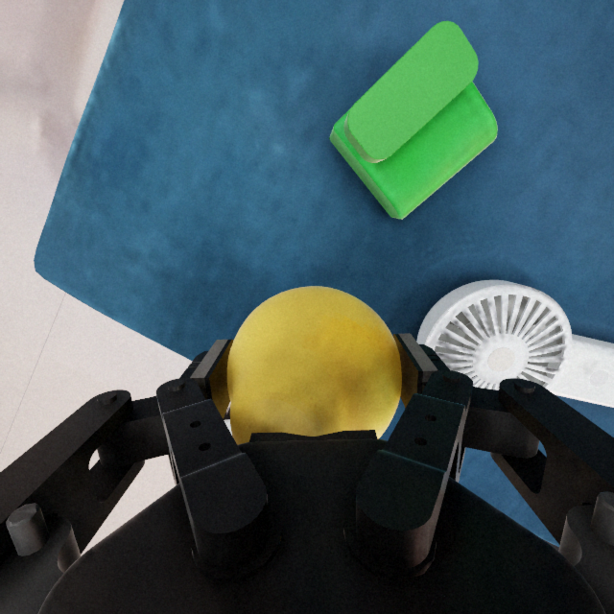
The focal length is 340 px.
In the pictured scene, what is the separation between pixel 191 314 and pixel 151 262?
43mm

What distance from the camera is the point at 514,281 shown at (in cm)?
22.9

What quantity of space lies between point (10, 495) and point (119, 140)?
0.20 m

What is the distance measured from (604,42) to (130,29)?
0.26m

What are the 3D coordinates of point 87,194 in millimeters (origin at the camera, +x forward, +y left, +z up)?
(212, 138, 71)

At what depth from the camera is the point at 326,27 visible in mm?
185

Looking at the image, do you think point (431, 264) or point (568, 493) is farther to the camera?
point (431, 264)

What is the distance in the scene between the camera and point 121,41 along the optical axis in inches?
7.37

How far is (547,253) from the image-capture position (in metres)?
0.22

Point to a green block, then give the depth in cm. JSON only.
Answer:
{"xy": [415, 139], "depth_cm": 17.0}

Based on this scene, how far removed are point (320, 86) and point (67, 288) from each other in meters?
0.21

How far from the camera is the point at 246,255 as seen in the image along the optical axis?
22.4cm

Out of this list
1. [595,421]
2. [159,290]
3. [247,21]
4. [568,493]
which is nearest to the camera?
[568,493]

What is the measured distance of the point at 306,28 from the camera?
0.18 metres

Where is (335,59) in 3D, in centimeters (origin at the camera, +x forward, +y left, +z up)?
(18.9, -1.6, 13.9)

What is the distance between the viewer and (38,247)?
0.22 metres

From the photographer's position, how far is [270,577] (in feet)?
0.17

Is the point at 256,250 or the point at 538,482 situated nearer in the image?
the point at 538,482
